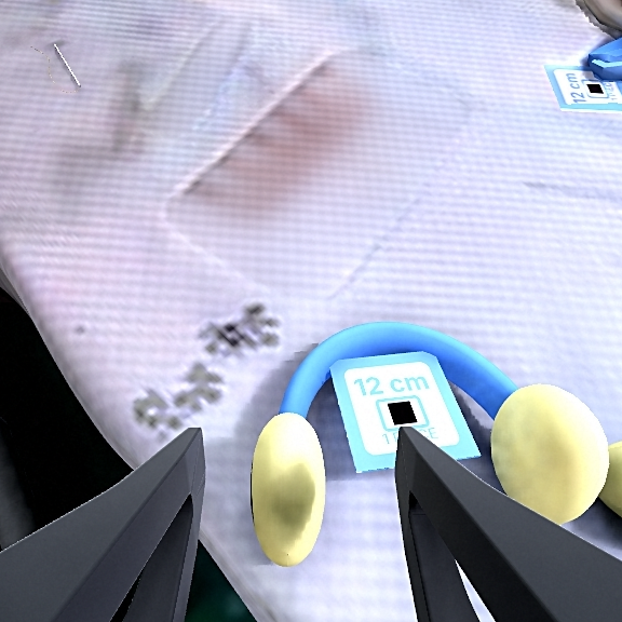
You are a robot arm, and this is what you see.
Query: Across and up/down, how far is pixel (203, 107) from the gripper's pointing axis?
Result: left 51 millimeters, up 55 millimeters
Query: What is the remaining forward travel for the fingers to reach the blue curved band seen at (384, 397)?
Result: 62 millimeters
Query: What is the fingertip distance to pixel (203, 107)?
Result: 224 millimeters
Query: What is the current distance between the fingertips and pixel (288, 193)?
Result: 165 millimeters
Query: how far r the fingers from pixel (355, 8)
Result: 320 millimeters
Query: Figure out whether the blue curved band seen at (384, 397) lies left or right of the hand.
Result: right
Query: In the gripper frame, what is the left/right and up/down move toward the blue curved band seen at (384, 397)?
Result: right 30 millimeters, down 29 millimeters
